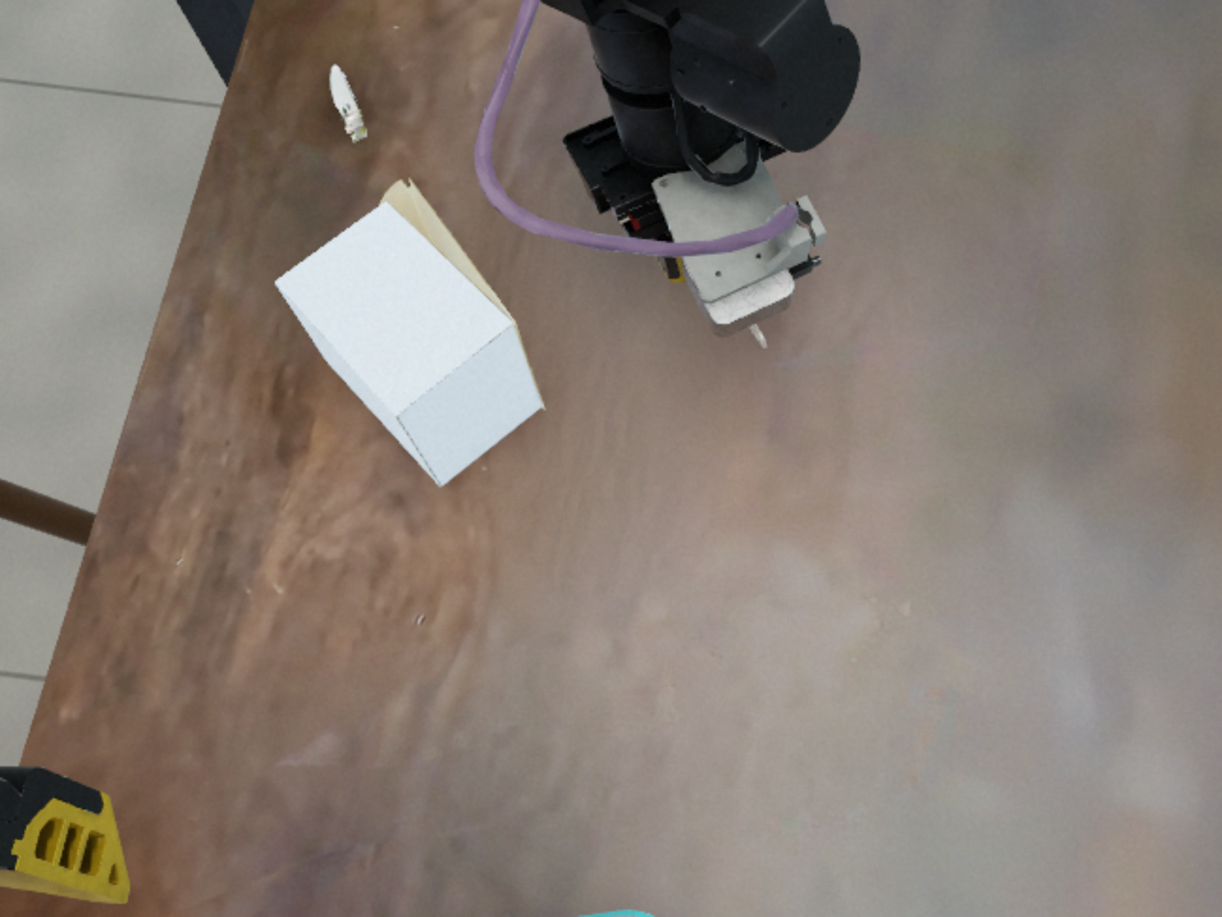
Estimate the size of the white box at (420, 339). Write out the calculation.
True size ≈ 12.9 cm
Endpoints: (341, 233), (497, 442)
Apparent size = √((497 − 341)² + (442 − 233)²) = 261 px
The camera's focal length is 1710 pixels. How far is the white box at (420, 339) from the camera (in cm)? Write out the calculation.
Depth = focal length × true size ÷ apparent size = 1710 × 12.9 ÷ 261 = 84.5 cm
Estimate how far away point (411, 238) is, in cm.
79.2
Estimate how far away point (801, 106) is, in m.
0.708
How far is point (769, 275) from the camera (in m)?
0.776
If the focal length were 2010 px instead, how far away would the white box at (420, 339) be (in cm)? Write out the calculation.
Depth = focal length × true size ÷ apparent size = 2010 × 12.9 ÷ 261 = 99.3 cm
